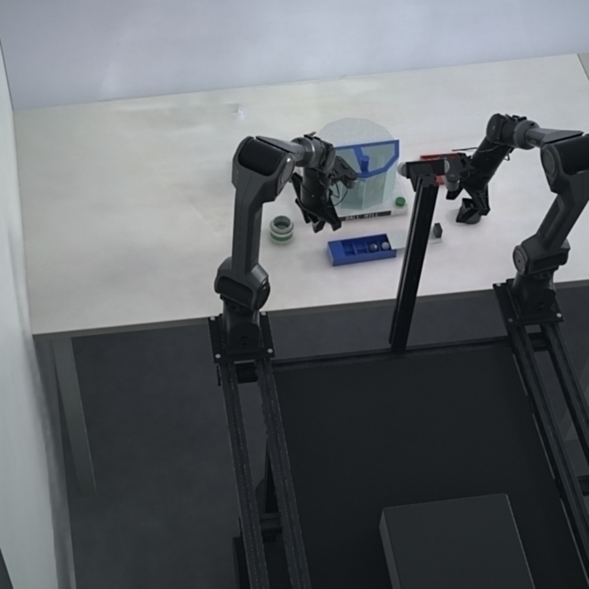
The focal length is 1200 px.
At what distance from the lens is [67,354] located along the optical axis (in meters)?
2.554

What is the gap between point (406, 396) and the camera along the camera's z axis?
238.3 centimetres

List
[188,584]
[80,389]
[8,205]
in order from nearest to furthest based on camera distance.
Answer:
[8,205] → [188,584] → [80,389]

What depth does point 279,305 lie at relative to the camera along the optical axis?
250.3 centimetres

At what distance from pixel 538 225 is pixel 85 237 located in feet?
3.263

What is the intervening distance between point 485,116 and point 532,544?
111.8 centimetres

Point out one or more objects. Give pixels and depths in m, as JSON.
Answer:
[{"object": "jar", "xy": [276, 233], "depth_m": 2.579}]

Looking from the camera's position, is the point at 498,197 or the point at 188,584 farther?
the point at 188,584

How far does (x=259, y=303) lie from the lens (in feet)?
7.526

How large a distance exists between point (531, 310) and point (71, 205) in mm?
1019

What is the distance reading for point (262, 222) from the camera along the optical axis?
2.642 meters

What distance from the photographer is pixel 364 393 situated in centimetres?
238.1

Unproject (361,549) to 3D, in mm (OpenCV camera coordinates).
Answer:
(121, 460, 2175)

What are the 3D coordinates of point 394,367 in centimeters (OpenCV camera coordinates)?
(20.1, 14.7, 242.4)

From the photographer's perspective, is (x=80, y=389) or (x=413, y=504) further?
(x=80, y=389)

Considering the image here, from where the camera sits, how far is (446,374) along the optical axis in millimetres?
2420

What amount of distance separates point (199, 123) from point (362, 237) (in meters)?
0.517

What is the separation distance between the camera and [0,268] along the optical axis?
6.155 feet
